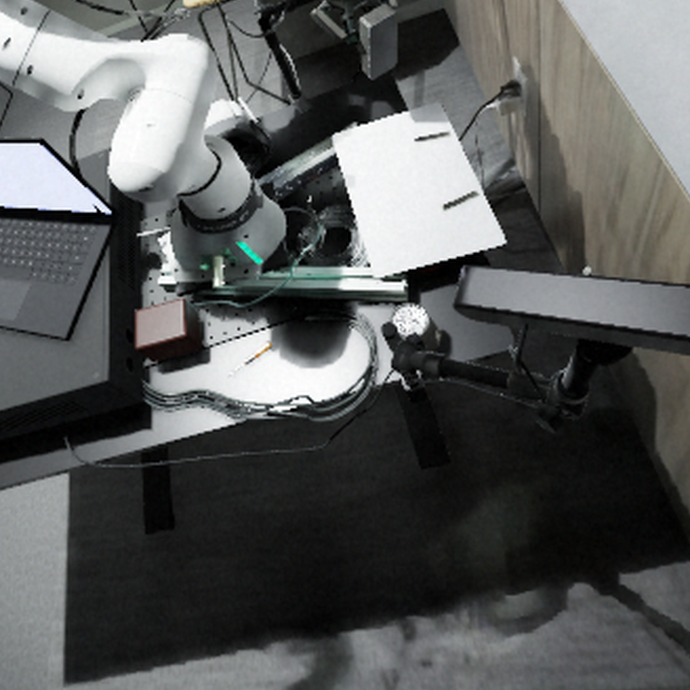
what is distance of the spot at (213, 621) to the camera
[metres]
1.71
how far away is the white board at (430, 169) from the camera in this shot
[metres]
1.04
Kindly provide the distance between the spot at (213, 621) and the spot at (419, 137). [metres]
1.27
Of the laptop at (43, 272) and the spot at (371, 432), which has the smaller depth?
laptop at (43, 272)
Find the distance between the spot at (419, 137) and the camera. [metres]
1.06
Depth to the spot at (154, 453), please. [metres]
1.77
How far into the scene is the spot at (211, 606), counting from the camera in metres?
1.72
